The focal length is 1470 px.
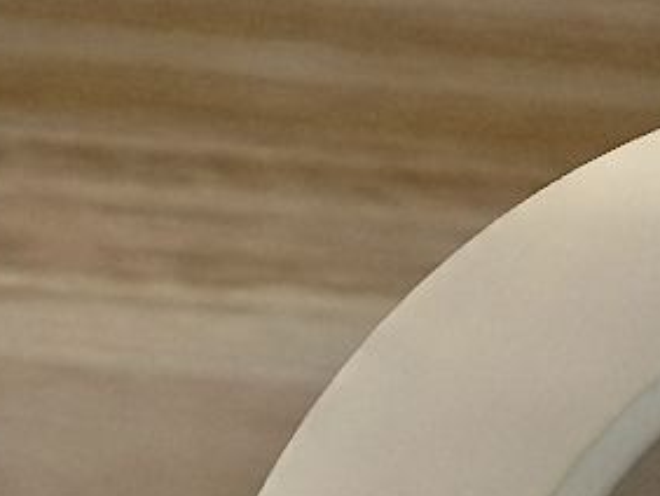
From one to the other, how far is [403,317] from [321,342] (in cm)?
5.9

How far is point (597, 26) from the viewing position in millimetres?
177

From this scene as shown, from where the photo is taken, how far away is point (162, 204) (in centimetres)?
16.5

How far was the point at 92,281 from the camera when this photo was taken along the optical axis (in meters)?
0.160

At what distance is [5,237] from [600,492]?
92mm

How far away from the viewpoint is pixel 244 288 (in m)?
0.159

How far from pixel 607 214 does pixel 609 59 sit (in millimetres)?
78

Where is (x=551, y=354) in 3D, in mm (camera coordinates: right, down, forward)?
(14, 7, 94)

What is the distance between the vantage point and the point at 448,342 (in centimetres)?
9.5

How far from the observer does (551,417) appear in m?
0.091

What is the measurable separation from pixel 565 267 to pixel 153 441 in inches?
2.53

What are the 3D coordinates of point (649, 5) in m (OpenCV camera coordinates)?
(0.039, -0.029, 0.178)

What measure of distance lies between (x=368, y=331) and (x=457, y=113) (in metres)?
0.031

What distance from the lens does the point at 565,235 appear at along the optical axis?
0.099m

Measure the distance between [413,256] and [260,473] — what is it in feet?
0.098

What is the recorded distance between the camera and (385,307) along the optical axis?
0.157 metres

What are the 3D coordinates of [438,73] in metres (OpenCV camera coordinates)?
(0.013, -0.021, 0.174)

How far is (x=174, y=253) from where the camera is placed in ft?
0.529
